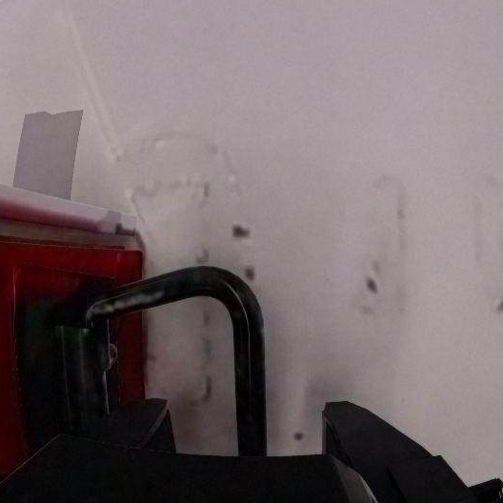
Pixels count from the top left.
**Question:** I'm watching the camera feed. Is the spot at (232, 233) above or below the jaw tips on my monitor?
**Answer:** above

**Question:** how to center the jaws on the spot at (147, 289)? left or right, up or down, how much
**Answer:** 0.028 meters left; 0.042 meters up

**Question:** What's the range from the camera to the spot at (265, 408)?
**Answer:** approximately 0.085 meters

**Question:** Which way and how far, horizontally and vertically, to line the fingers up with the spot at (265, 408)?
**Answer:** 0.004 meters right; 0.009 meters up

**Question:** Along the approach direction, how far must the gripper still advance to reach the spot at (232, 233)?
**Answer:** approximately 0.049 meters

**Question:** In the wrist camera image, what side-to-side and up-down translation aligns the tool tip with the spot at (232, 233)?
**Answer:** 0.009 meters left; 0.058 meters up

